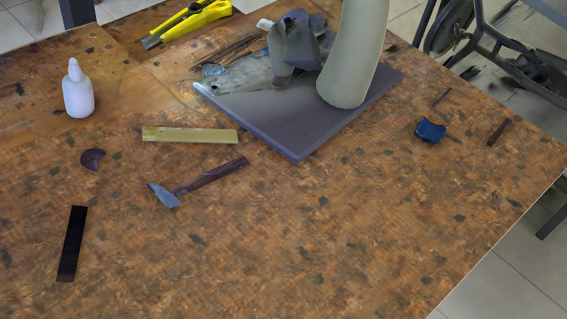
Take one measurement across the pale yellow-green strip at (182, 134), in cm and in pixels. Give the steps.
Physical size ≈ 10.6 cm
Opposite edges: (141, 133), (237, 136)
Apparent size = √((237 − 141)² + (136 − 133)²) = 96 px
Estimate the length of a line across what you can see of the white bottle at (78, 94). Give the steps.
Physical size ≈ 3.2 cm
Opposite edges: (63, 97), (92, 93)
Apparent size = √((92 − 63)² + (97 − 93)²) = 29 px
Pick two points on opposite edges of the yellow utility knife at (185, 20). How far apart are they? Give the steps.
Physical size ≈ 3.3 cm
Opposite edges: (181, 10), (190, 31)
Apparent size = √((190 − 181)² + (31 − 10)²) = 23 px
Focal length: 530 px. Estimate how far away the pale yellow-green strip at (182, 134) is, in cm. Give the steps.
Distance = focal length × physical size / apparent size = 530 × 10.6 / 96 = 58.5 cm
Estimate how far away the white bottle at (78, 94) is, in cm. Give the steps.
Distance = focal length × physical size / apparent size = 530 × 3.2 / 29 = 58.5 cm
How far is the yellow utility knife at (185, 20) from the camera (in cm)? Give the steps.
Distance = focal length × physical size / apparent size = 530 × 3.3 / 23 = 76.0 cm
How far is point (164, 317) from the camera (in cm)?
45.6
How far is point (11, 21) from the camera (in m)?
1.972
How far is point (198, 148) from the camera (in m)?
0.585
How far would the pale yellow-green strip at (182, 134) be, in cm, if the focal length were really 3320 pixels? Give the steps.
Distance = focal length × physical size / apparent size = 3320 × 10.6 / 96 = 366.6 cm
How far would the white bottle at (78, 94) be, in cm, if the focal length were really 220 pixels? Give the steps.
Distance = focal length × physical size / apparent size = 220 × 3.2 / 29 = 24.3 cm
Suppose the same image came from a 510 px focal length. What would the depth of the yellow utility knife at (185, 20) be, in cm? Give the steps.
Distance = focal length × physical size / apparent size = 510 × 3.3 / 23 = 73.2 cm
